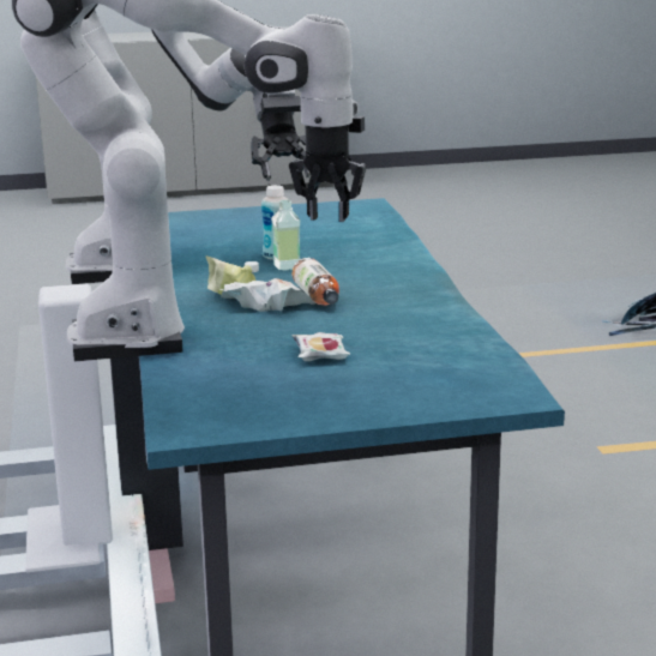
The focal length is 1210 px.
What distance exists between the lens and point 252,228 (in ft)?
10.333

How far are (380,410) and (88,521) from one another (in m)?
0.946

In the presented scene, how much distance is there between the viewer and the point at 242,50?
84.26 inches

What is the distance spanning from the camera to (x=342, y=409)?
2038 mm

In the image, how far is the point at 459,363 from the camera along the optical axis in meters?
2.226

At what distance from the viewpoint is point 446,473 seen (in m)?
3.468

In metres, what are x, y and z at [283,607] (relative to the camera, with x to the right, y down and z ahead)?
(-0.104, 0.653, 2.827)

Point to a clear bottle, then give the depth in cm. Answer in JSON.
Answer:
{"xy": [288, 236], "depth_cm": 276.4}

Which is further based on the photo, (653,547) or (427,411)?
(653,547)

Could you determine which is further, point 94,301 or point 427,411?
point 94,301

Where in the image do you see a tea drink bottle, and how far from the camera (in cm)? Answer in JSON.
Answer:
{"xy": [313, 270], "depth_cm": 257.2}

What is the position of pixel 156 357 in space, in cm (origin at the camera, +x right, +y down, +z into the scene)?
(-32.2, 5.6, 227.8)

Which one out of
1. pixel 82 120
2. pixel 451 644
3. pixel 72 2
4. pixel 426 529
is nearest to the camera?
pixel 72 2

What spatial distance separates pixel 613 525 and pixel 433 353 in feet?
3.750

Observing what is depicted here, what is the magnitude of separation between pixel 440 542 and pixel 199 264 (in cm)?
94.7

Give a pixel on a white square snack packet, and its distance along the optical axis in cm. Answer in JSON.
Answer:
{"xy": [308, 342], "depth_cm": 226.3}

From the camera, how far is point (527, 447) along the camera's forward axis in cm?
361.7

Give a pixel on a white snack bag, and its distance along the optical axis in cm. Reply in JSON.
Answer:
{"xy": [257, 293], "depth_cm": 250.9}

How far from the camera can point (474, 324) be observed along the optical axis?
7.966 feet

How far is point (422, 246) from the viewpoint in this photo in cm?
296.6

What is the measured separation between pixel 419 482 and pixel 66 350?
124.8 centimetres
